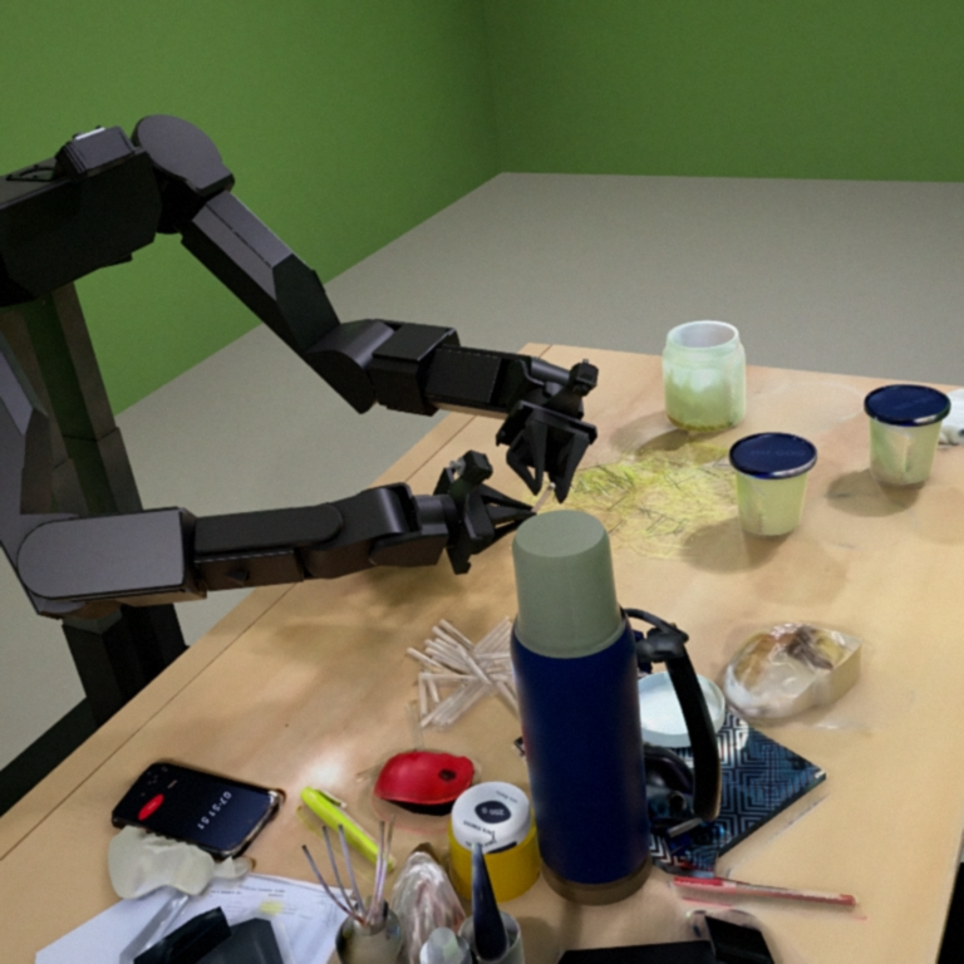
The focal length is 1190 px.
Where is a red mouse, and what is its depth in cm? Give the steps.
Location: (433, 778)
Edge pixels: (420, 814), (426, 752)
Size in pixels = √((426 - 420)² + (814 - 752)²) = 62 px
True size ≈ 5.9 cm
Depth = focal length · true size / size in pixels = 1190 · 5.9 / 62 = 113.2 cm
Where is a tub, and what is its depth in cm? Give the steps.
Location: (753, 496)
Edge pixels: (736, 501), (803, 503)
Size in pixels = √((803 - 736)² + (503 - 501)²) = 67 px
True size ≈ 7.9 cm
Depth = focal length · true size / size in pixels = 1190 · 7.9 / 67 = 140.3 cm
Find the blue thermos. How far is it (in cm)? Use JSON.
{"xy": [583, 739], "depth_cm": 90.2}
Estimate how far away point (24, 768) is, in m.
2.013
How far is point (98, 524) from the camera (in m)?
1.180
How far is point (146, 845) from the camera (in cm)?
110.1
